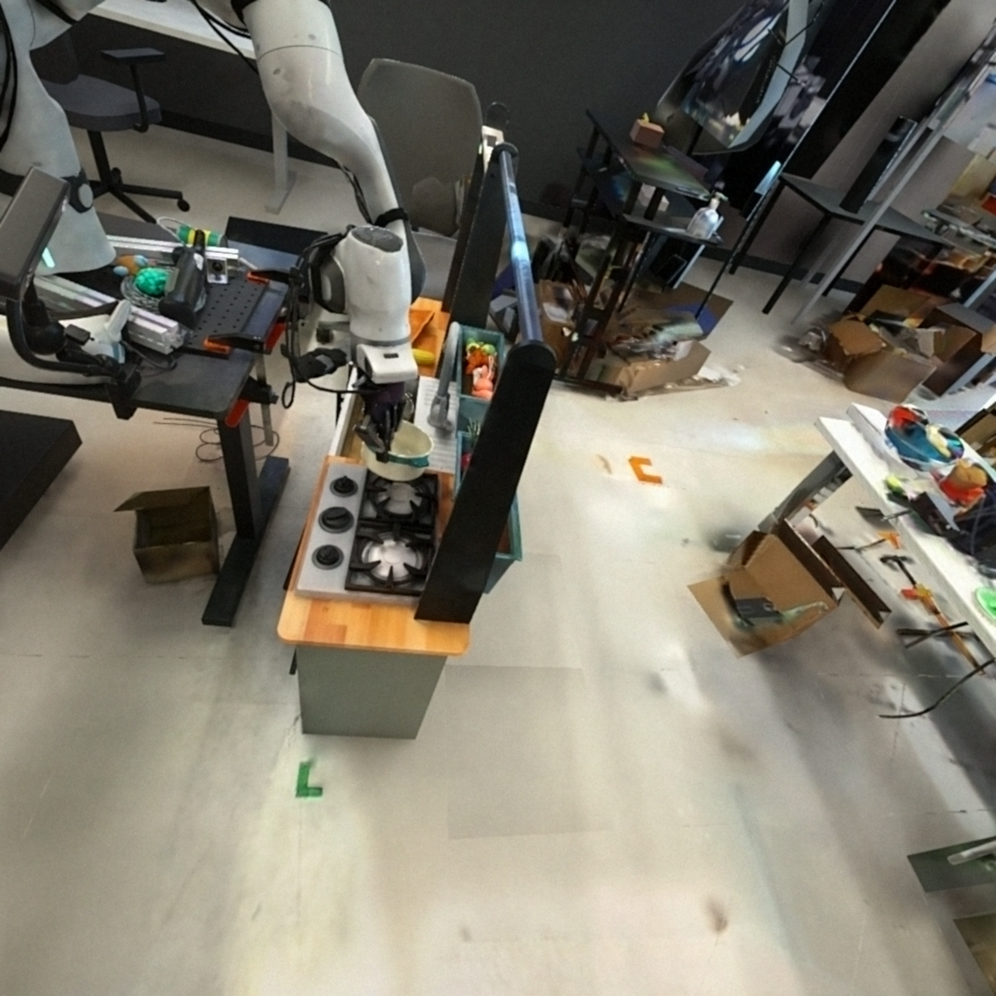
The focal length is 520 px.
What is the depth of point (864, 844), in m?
1.34
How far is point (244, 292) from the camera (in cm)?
105.1
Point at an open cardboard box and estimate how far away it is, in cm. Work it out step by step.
Location: (165, 548)
Edge pixels: (161, 490), (174, 579)
Apparent span = √((174 - 161)² + (579 - 490)²) = 90 px
True span ≈ 23.8 cm
Distance = focal length × true span / apparent span = 520 × 23.8 / 90 = 137.5 cm
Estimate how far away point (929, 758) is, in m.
1.57
